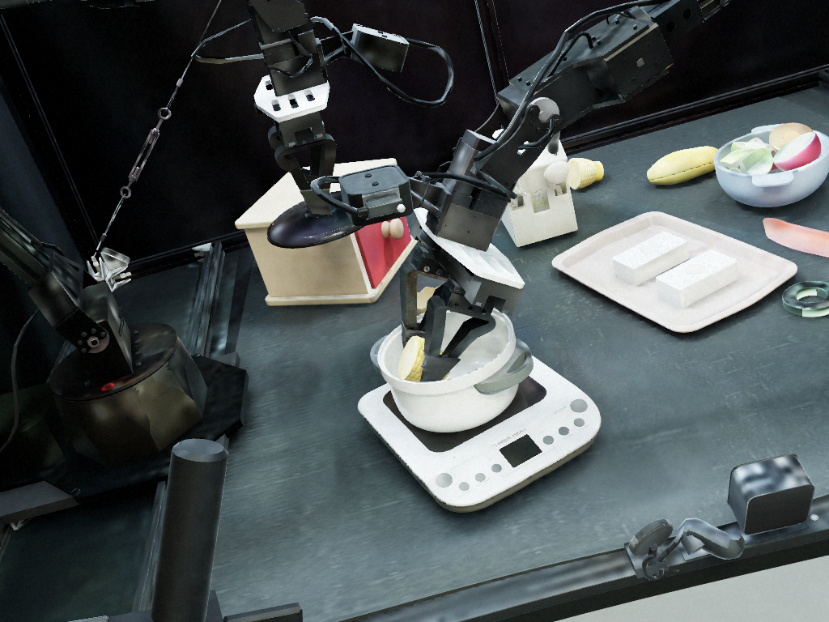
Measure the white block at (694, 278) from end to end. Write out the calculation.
Real size ~ 7.8 cm
Endpoints: (660, 297), (734, 258)
Apparent size = sqrt((734 - 660)**2 + (297 - 258)**2) = 84 px
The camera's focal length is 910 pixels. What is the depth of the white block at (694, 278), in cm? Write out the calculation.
Depth = focal length * real size / apparent size = 910 * 7.8 / 84 = 84.5 cm
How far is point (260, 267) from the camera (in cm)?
106.9
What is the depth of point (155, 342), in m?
0.87
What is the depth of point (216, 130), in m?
1.21
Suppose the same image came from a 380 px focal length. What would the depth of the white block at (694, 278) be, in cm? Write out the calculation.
Depth = focal length * real size / apparent size = 380 * 7.8 / 84 = 35.3 cm
